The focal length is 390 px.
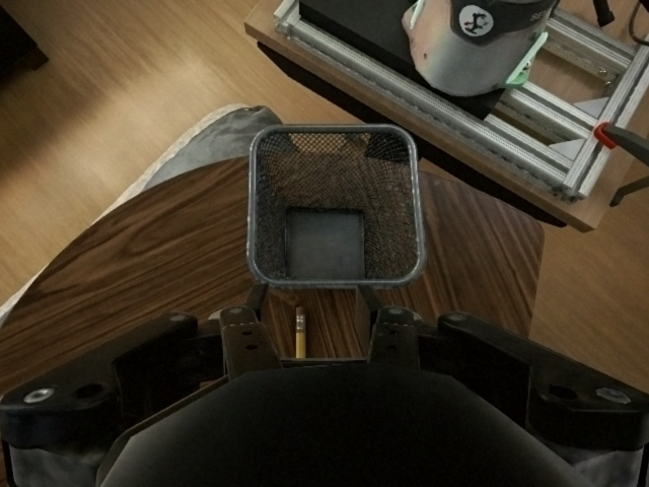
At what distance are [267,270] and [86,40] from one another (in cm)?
161.2

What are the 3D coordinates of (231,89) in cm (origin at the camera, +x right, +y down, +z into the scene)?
(-33.6, -55.2, 139.6)

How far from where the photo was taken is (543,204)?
59.3 cm

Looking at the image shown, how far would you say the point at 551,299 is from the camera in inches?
52.21

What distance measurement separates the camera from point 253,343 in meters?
0.097

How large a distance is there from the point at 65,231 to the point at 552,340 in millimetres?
1622

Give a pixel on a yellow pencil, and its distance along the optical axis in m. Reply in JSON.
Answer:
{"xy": [301, 316], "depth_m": 0.311}

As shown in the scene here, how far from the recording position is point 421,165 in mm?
1388

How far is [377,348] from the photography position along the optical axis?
96 mm

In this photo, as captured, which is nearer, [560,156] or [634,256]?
[560,156]

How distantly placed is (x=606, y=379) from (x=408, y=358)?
0.045m

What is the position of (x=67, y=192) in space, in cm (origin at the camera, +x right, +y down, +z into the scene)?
(-87.3, -17.3, 128.2)

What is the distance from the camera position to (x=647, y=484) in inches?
32.42

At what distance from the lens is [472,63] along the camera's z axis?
1.601 ft

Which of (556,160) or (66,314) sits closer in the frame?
(66,314)

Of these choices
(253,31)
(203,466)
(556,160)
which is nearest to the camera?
(203,466)

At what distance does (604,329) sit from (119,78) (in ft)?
6.088

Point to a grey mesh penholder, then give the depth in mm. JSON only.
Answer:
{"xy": [327, 239], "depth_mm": 331}

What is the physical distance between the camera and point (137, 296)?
313mm
